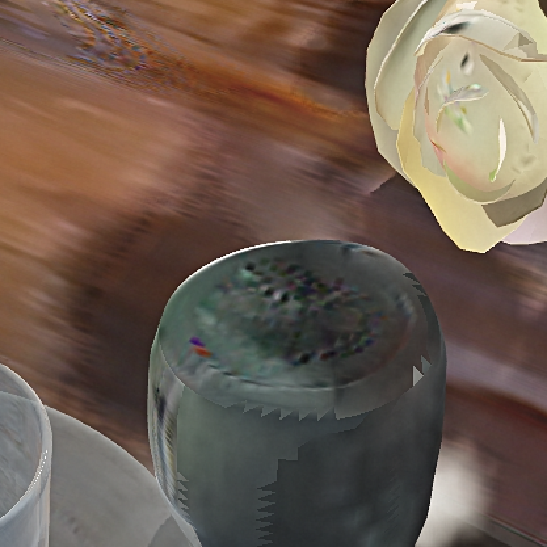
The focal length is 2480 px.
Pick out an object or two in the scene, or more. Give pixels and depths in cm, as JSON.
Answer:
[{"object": "dark green speaker", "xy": [294, 420], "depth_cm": 76.2}]

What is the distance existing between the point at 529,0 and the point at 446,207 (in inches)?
2.91

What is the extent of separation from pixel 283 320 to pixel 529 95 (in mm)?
119

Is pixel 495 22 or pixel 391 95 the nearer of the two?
pixel 495 22

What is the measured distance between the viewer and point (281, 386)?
2.512 feet

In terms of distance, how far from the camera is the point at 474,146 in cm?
72.9

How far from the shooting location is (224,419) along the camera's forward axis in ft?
2.52

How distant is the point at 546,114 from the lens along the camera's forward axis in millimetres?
723

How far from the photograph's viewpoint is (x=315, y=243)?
80.7cm

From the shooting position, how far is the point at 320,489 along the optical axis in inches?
30.71

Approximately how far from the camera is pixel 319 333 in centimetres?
78.2

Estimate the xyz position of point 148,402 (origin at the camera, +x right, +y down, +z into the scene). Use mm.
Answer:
(-40, 42, 803)

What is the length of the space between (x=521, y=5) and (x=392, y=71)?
51 mm

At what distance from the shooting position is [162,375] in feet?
2.57

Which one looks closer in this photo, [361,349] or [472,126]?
[472,126]

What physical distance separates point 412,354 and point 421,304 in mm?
24

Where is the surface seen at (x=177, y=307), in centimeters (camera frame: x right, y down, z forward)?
(-3.0, 1.1, 78.9)
